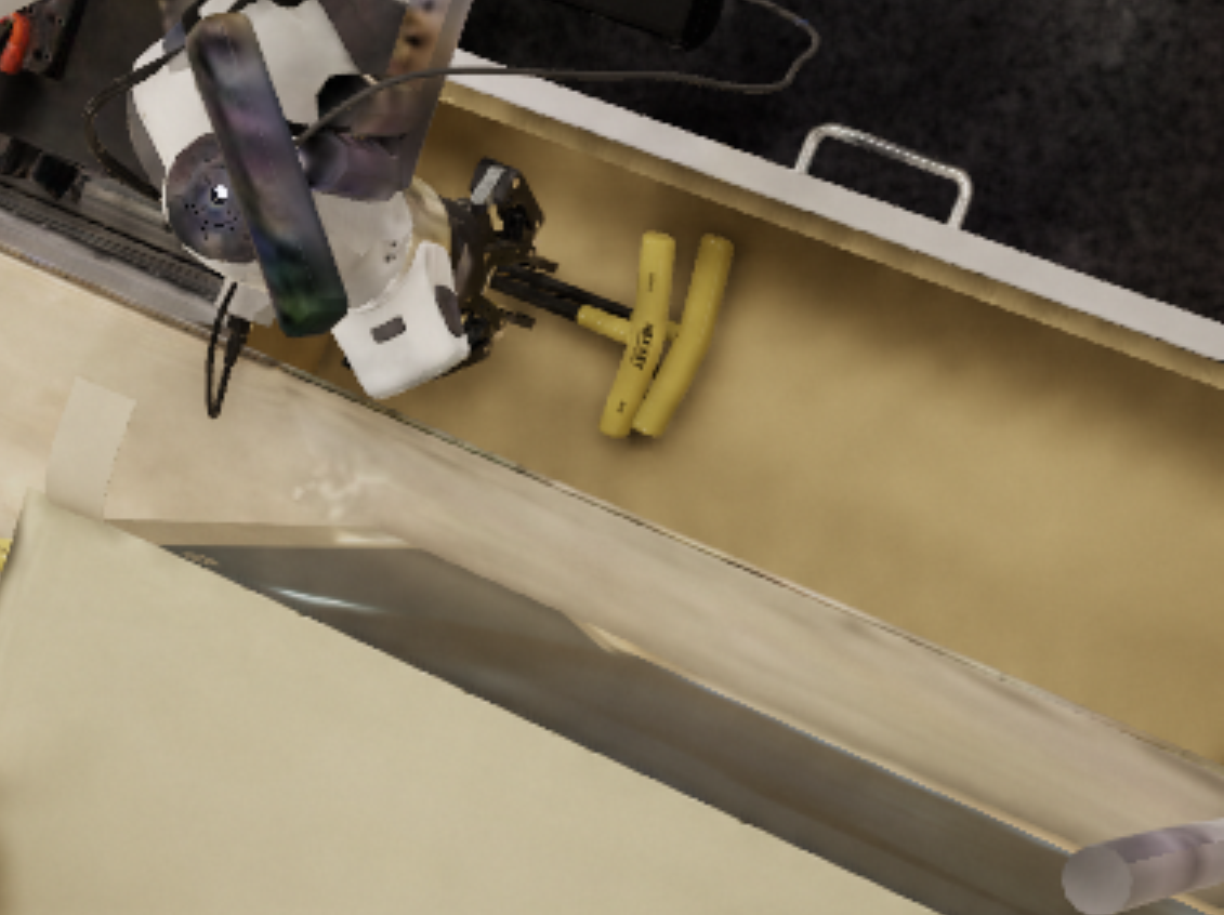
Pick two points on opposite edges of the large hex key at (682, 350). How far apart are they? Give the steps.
Actual span ~ 12.9 cm
Endpoints: (653, 437), (720, 237)
Span in pixels = sqrt((720 - 653)**2 + (437 - 237)**2) = 211 px
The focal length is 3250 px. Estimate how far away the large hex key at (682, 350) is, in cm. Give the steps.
Distance from the camera = focal length * actual span / span in pixels = 3250 * 12.9 / 211 = 198.7 cm
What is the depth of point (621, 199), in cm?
202.8
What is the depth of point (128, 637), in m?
1.600
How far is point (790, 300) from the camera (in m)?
1.971
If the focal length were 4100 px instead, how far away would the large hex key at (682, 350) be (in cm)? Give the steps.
Distance from the camera = focal length * actual span / span in pixels = 4100 * 12.9 / 211 = 250.7 cm
